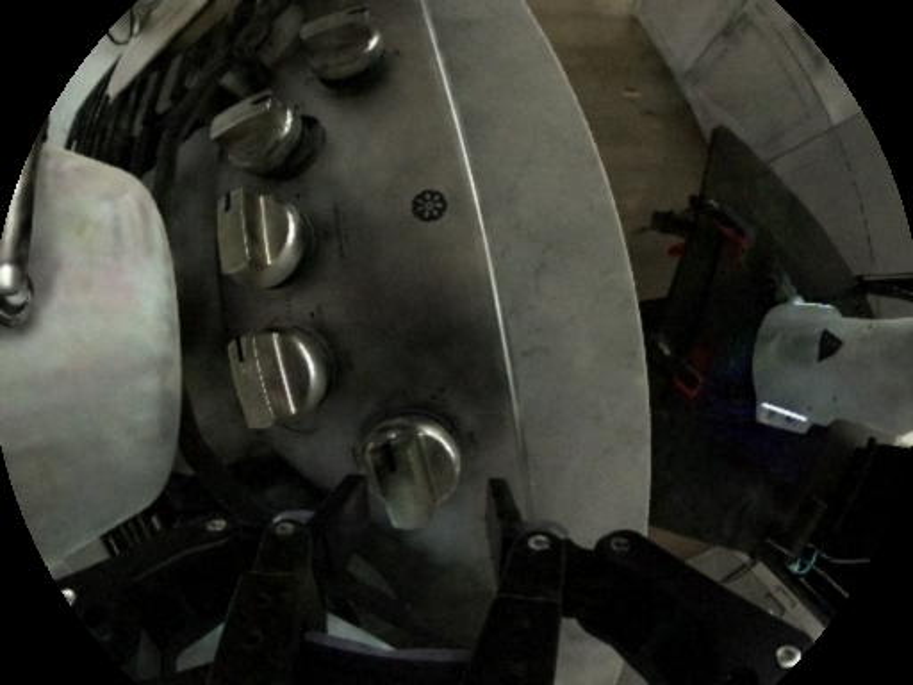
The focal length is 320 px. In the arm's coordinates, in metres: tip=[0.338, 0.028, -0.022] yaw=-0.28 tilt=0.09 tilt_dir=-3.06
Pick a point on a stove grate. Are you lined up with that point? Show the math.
Stove grate: at (250, 65)
Where the gripper would land: (431, 482)
Gap right in the picture ≈ -0.123 m
Gap up in the picture ≈ 0.234 m
Picture right, in the arm's axes = (cos(yaw), sin(yaw)) = (cos(-0.28), sin(-0.28)) = (0.961, -0.276)
Picture up, in the arm's axes = (-sin(yaw), cos(yaw)) = (0.276, 0.961)
Move = gap right × picture right + gap up × picture up = -0.123 × (0.961, -0.276) + 0.234 × (0.276, 0.961) = (-0.054, 0.259) m
New position = tip + move = (0.338, 0.028) + (-0.054, 0.259) = (0.284, 0.287) m
Length of the move = √((-0.054)² + 0.259²) = 0.265 m
Lined up (within 0.02 m)? 0.265 ≥ 0.02, so no
